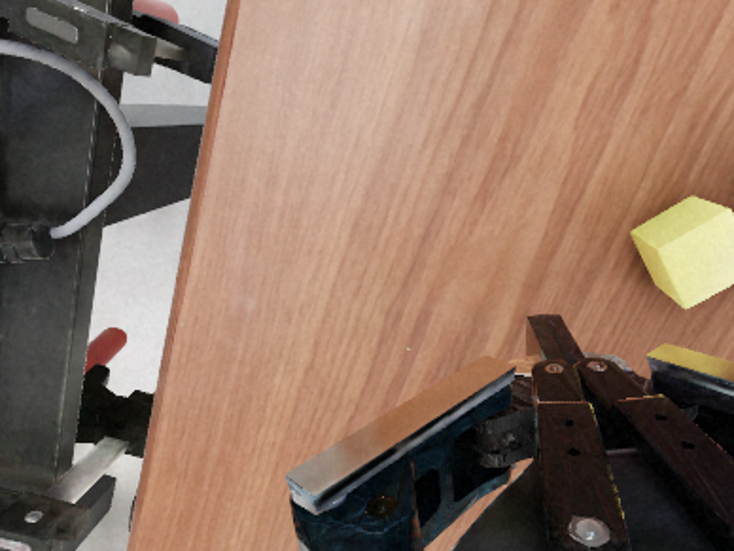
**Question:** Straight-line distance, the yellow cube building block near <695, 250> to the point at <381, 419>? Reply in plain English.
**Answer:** Roughly 13.7cm in a straight line.

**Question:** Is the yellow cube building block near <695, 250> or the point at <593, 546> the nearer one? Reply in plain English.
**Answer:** The point at <593, 546> is closer.

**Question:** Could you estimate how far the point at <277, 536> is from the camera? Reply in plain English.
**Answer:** About 27.4cm from the camera.

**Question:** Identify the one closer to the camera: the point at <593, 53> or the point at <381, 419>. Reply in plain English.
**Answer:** The point at <381, 419> is closest.

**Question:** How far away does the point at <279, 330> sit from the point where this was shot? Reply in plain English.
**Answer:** Close to 23.3cm.

